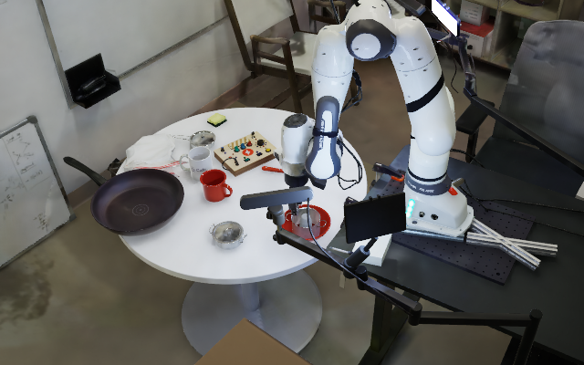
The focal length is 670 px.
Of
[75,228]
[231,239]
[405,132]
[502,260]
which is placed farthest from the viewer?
[405,132]

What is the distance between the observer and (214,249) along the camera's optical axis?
84.39 inches

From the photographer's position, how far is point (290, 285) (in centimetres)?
294.0

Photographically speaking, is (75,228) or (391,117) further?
(391,117)

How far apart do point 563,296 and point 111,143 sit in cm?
235.7

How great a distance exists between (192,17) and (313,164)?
1.926 meters

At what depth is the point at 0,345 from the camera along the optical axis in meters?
2.780

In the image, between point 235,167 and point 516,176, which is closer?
point 235,167

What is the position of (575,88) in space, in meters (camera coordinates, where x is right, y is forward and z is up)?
(1.085, 2.561, 0.358)

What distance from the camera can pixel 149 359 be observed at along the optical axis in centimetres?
270.3

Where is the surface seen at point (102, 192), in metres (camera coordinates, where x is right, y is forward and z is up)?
(-0.654, 2.309, -0.033)

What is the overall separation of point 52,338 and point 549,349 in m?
2.001

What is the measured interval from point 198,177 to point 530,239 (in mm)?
1131

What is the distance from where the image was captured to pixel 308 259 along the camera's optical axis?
2098 millimetres

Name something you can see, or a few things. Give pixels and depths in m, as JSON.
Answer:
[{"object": "armchair", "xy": [291, 67], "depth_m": 3.408}, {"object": "wooden switch board toy", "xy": [251, 151], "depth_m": 2.470}, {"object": "white mug", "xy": [195, 159], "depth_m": 2.416}, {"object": "red mug", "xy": [212, 182], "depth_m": 2.347}, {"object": "black frying pan", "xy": [148, 209], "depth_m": 2.288}, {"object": "white towel", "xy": [157, 147], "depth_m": 2.525}]

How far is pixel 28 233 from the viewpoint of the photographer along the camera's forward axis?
3152mm

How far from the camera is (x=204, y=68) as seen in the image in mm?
3734

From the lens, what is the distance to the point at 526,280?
186.7 centimetres
